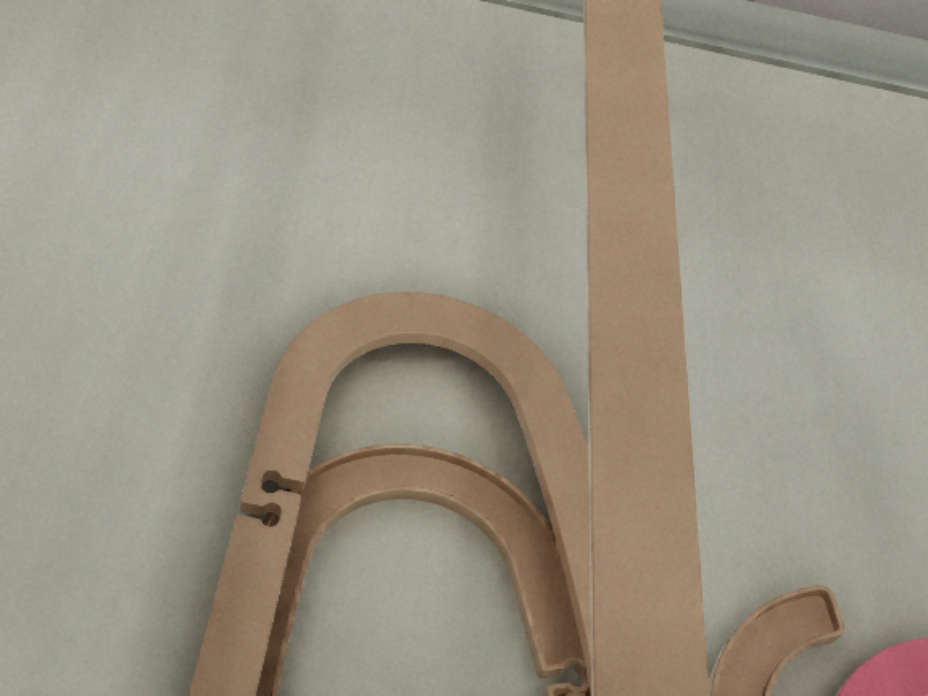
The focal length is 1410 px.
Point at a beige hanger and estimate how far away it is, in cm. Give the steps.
Location: (622, 295)
Edge pixels: (588, 349), (684, 347)
Size in the image = sqrt((684 - 588)^2 + (349 - 347)^2) = 96 px
Real size: about 1.3 cm
Distance from the camera = focal length * real size / size in the image = 1410 * 1.3 / 96 = 19.1 cm
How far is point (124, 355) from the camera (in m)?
0.352
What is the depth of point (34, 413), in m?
0.338
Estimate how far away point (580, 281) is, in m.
0.395
